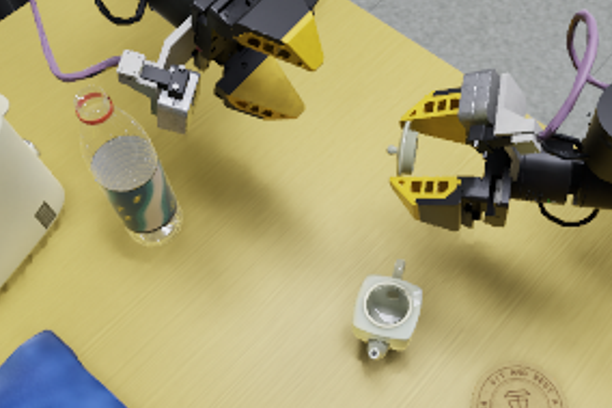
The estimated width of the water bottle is 6 cm.
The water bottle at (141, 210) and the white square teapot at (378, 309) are 26 cm apart.
